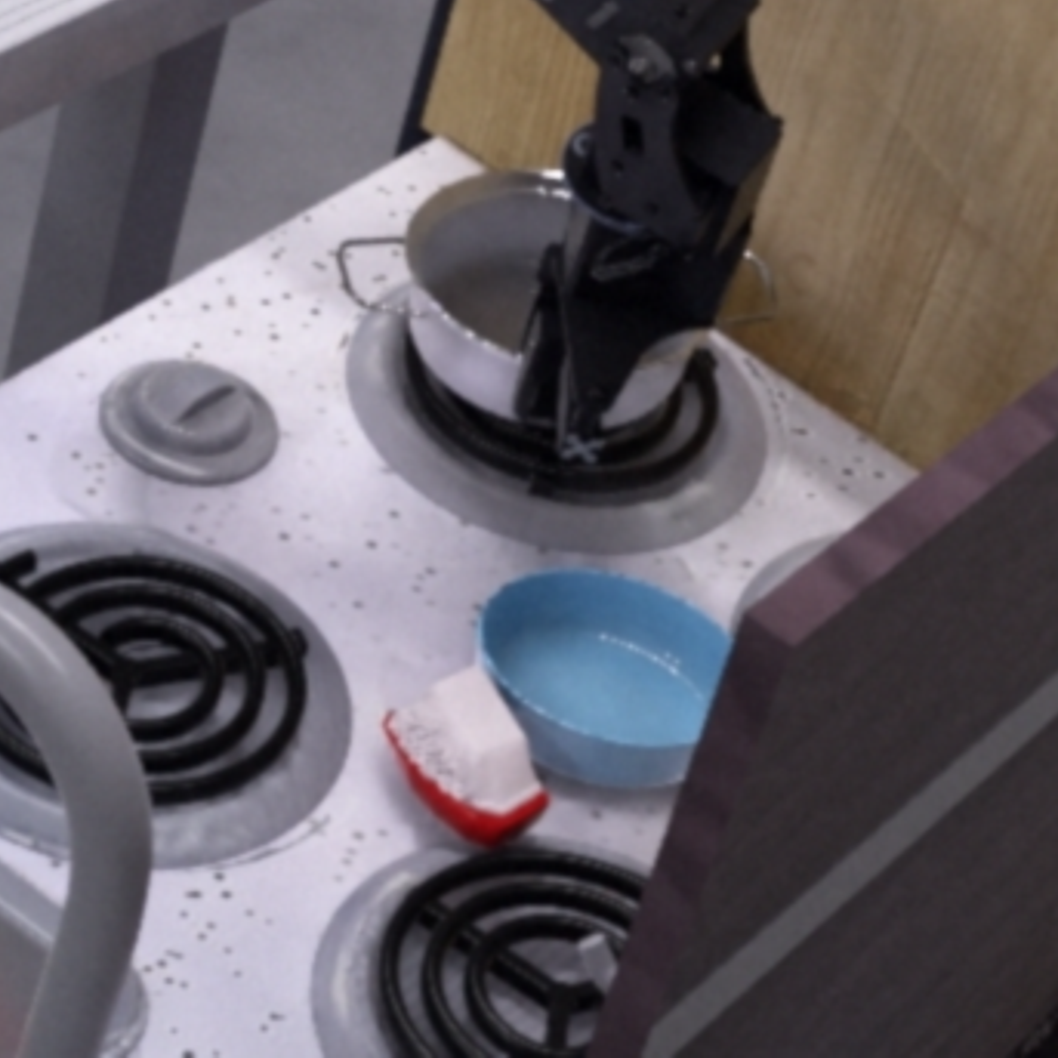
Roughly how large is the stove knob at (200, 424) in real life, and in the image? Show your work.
Real size: about 5.6 cm
Edges: (99, 404), (280, 441)
Size in the image = sqrt((280 - 99)^2 + (441 - 404)^2) = 185 px
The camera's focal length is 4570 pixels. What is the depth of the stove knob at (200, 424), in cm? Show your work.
Depth = focal length * real size / size in the image = 4570 * 5.6 / 185 = 138.3 cm
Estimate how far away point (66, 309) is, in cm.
175.5
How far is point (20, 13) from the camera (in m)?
1.548
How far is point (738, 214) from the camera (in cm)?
129.2
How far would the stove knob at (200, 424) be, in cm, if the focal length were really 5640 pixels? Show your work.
Depth = focal length * real size / size in the image = 5640 * 5.6 / 185 = 170.7 cm
